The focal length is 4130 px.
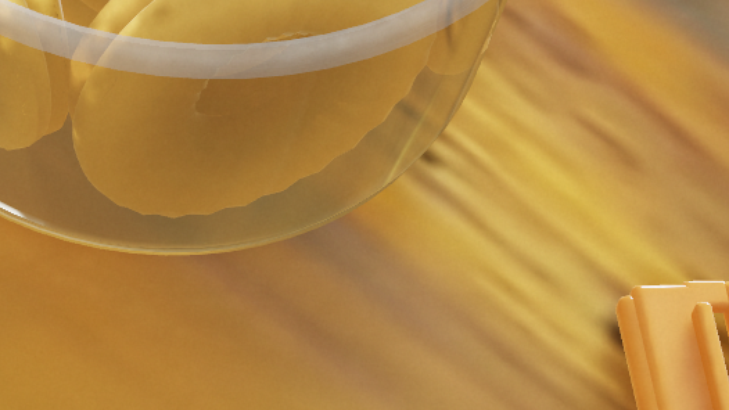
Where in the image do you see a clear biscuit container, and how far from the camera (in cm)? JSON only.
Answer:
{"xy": [212, 161], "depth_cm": 58.2}

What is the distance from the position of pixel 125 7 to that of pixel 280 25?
0.072ft

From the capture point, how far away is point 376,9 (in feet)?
1.924

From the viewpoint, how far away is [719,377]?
0.599 m

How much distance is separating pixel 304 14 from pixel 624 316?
0.070m

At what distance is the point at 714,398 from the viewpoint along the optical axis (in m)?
0.598

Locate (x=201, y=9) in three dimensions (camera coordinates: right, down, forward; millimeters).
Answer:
(-22, -27, 569)

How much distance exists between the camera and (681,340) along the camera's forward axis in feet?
1.986

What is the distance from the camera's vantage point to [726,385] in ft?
1.962

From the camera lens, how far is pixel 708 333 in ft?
1.979

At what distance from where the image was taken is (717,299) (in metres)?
0.611

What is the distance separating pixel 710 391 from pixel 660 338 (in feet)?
0.037

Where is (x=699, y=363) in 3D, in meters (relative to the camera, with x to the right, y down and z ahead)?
(0.049, 0.023, 0.603)

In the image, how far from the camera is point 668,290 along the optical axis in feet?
2.003
